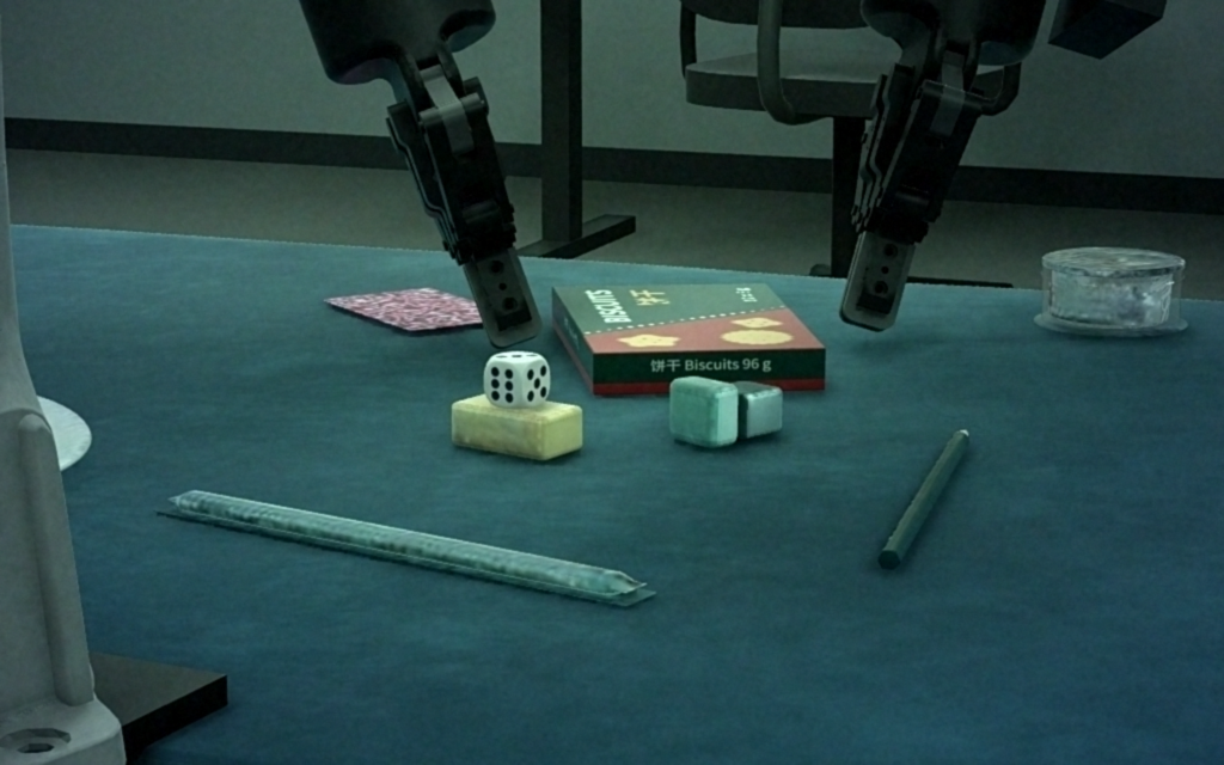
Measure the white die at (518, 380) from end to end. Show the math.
Actual size: about 2.3 cm
Edges: (484, 380), (549, 380)
Apparent size = 549 - 484 = 65 px
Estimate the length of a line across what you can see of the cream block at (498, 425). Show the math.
Actual size: about 4.7 cm
Edges: (452, 420), (581, 434)
Apparent size = sqrt((581 - 452)^2 + (434 - 420)^2) = 130 px
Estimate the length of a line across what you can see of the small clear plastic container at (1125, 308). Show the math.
Actual size: about 5.9 cm
Edges: (1042, 306), (1180, 310)
Apparent size = sqrt((1180 - 1042)^2 + (310 - 306)^2) = 138 px
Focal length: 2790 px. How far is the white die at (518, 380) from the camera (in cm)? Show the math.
Distance from the camera = focal length * actual size / apparent size = 2790 * 2.3 / 65 = 98.7 cm
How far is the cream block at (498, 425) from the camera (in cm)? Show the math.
Distance from the camera = focal length * actual size / apparent size = 2790 * 4.7 / 130 = 100.9 cm
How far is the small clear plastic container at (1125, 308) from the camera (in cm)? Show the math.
Distance from the camera = focal length * actual size / apparent size = 2790 * 5.9 / 138 = 119.3 cm
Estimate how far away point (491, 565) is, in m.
0.83
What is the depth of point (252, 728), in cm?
70.8
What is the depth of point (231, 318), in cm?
123.5
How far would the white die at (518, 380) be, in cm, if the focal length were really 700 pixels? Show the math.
Distance from the camera = focal length * actual size / apparent size = 700 * 2.3 / 65 = 24.8 cm
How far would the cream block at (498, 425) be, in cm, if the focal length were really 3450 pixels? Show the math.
Distance from the camera = focal length * actual size / apparent size = 3450 * 4.7 / 130 = 124.7 cm
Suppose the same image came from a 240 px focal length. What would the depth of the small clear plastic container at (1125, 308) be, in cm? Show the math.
Distance from the camera = focal length * actual size / apparent size = 240 * 5.9 / 138 = 10.3 cm
